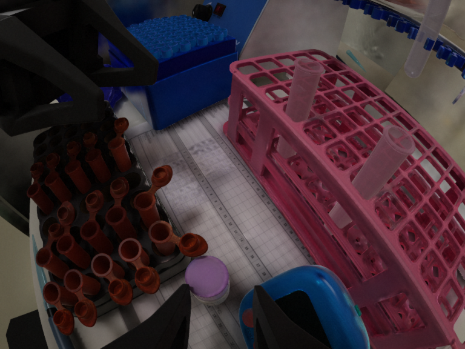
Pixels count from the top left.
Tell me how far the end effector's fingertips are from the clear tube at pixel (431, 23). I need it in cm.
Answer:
21
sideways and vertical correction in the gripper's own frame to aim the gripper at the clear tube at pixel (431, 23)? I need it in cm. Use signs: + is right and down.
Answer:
+14, -15
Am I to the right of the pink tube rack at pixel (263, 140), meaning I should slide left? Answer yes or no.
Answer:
No
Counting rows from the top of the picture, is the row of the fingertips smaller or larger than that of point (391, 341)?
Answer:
Smaller
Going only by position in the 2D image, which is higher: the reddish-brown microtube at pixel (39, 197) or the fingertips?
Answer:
The reddish-brown microtube at pixel (39, 197)
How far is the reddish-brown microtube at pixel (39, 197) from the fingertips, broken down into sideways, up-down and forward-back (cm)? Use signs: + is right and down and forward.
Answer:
-13, -3, +4
